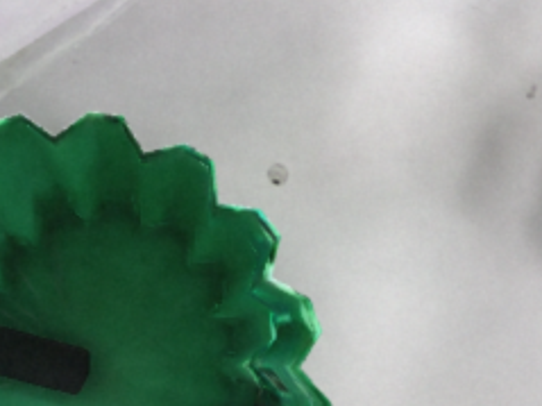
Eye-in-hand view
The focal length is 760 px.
which is deeper the spot at pixel (164, 162) or the dark usb stick near (1, 345)
The dark usb stick near (1, 345).
How far apart are the dark usb stick near (1, 345) and the spot at pixel (69, 379) in real space, point to point (cm)?
Around 3.1 centimeters.
Tell me the distance between the spot at pixel (51, 404) and the spot at pixel (212, 273). (Unit: cm)
Around 8.4 centimeters.
In this picture, how far from the camera is the spot at pixel (51, 404) (cm)?
Around 29.6 centimeters.
How far would I have to move to get from the spot at pixel (10, 216) to the spot at pixel (214, 345) in a straight line (cm)?
Around 9.7 centimeters.
Distance between the spot at pixel (164, 162) and the spot at pixel (166, 225) please
(Unit: cm)
Around 8.1 centimeters.
What's the distance to the spot at pixel (212, 273) from the camera position (cm)?
Around 31.4 centimeters.
